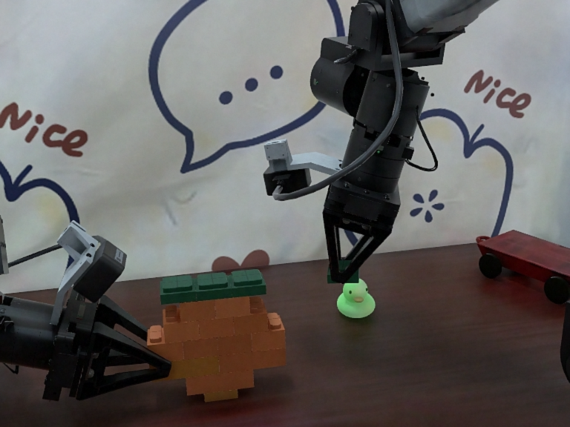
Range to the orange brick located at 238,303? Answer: 58.9 centimeters
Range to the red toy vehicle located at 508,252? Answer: 83.6 centimeters
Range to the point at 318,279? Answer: 87.1 centimeters
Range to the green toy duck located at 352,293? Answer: 74.4 centimeters
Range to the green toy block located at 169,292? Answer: 57.6 centimeters
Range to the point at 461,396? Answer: 60.9 centimeters
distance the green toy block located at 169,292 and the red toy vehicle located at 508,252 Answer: 46.8 centimeters
